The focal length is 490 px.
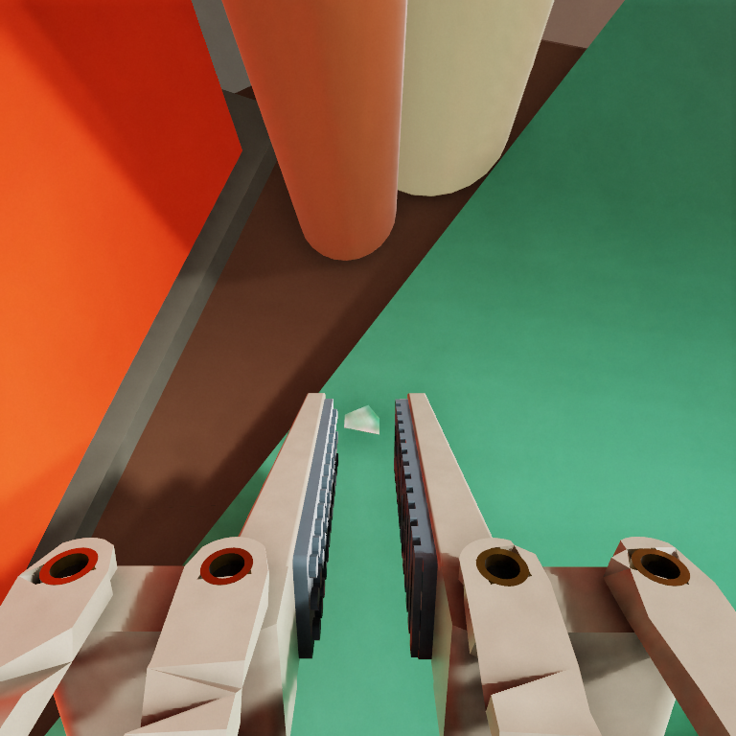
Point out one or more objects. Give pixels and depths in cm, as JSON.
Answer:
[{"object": "small white scrap", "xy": [358, 423], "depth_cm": 14.5}, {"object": "long orange cylinder", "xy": [323, 137], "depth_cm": 11.9}]

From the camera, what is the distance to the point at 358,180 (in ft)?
0.460

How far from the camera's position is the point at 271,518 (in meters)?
0.074

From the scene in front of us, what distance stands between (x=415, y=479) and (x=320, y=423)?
0.028 m

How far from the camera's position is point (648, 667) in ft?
0.184

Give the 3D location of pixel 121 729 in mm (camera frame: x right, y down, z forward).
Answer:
(-30, 44, 60)

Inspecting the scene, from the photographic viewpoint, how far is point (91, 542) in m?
0.061

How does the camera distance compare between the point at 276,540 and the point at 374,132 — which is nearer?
the point at 276,540

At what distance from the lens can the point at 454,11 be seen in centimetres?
11.6

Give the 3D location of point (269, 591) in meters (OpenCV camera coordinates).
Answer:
(-0.012, 0.027, 0.060)

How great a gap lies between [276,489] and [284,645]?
25 millimetres

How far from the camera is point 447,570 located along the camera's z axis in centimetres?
6.3

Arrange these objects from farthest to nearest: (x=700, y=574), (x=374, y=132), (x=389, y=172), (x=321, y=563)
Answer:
(x=389, y=172), (x=374, y=132), (x=321, y=563), (x=700, y=574)

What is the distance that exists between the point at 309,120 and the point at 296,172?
26 mm

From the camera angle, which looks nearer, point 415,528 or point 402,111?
point 415,528

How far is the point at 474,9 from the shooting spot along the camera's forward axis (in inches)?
4.58

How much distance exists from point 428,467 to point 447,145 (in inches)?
4.77

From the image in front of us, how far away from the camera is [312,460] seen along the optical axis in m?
0.091
